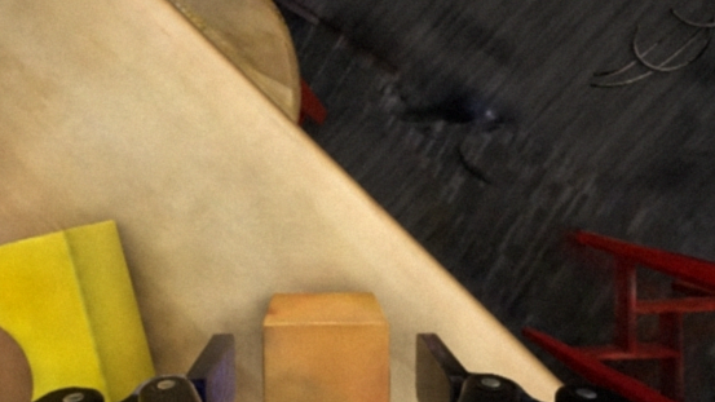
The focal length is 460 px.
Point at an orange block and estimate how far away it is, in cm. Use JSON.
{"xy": [347, 374], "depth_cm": 13.4}
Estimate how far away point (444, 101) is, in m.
1.128
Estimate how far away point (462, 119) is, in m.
1.130
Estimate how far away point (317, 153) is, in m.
0.175
